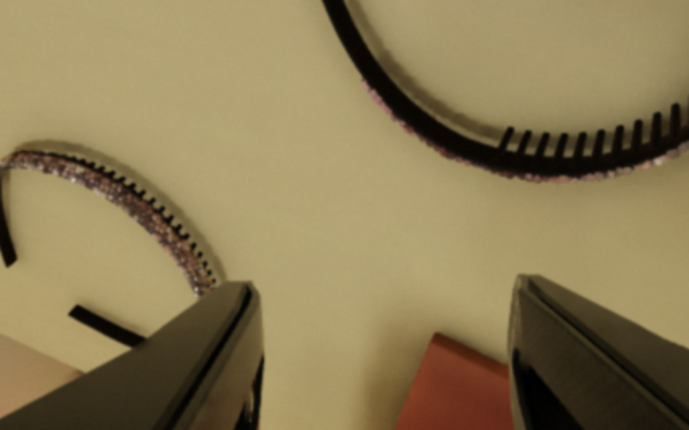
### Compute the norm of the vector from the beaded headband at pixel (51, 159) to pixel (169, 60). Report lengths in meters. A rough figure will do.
Approximately 0.09m.

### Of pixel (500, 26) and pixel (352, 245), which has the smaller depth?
Pixel (500, 26).

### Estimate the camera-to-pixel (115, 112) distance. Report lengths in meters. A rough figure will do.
Approximately 0.31m.

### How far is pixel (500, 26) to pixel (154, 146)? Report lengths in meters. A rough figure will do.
Approximately 0.16m.

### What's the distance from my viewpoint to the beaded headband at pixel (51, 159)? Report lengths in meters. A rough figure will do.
Approximately 0.33m.

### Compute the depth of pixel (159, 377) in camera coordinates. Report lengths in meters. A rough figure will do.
Approximately 0.08m.

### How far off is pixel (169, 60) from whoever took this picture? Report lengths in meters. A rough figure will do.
Approximately 0.28m.

